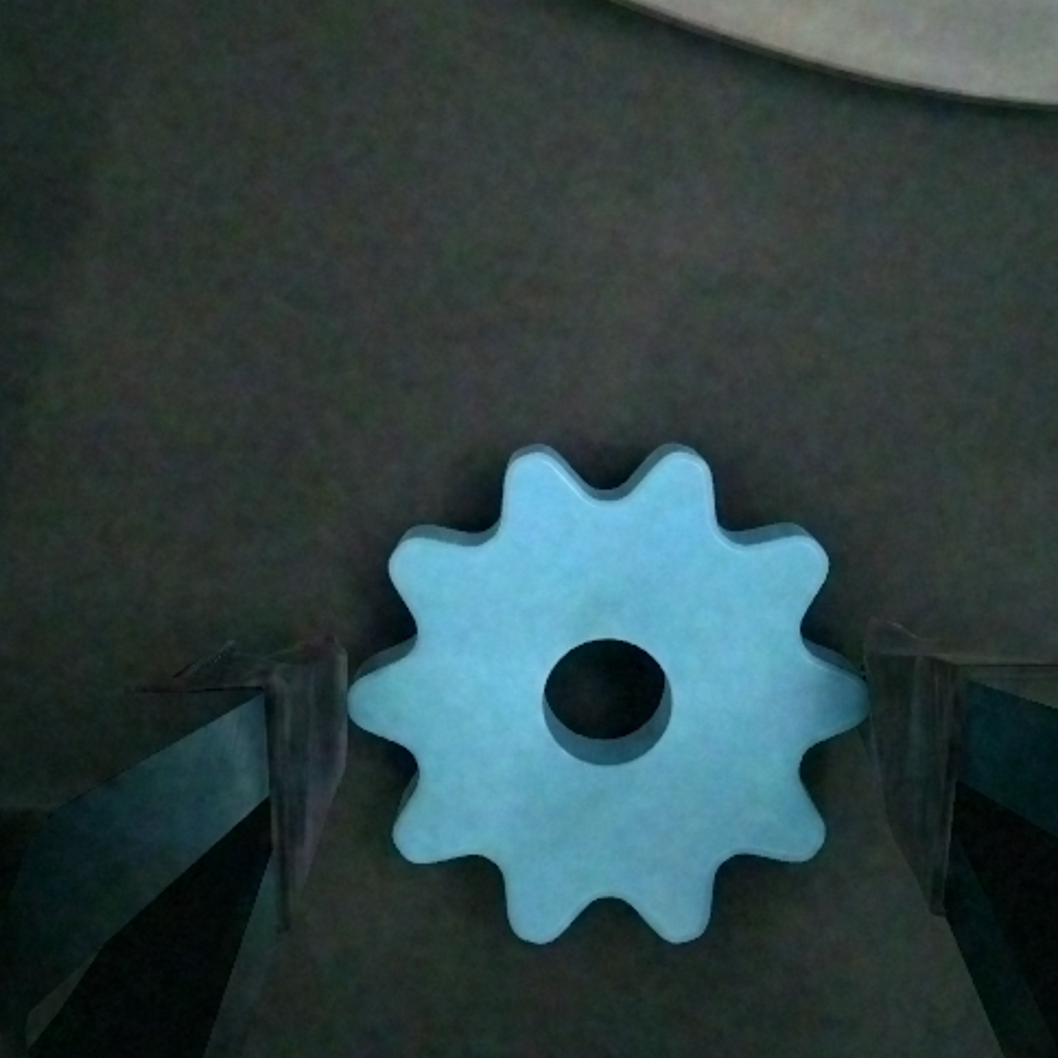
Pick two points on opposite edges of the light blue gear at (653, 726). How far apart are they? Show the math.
Physical size ~ 5.4 cm
Edges: (396, 546), (821, 844)
Apparent size = sqrt((821 - 396)**2 + (844 - 546)**2) = 519 px
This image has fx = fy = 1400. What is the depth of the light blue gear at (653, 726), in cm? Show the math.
Distance from the camera = focal length * physical size / apparent size = 1400 * 5.4 / 519 = 14.6 cm
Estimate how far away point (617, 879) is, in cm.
14.7
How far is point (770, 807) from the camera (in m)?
0.146
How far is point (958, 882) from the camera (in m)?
0.124
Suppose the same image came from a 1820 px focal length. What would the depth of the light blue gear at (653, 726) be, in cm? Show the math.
Distance from the camera = focal length * physical size / apparent size = 1820 * 5.4 / 519 = 18.9 cm
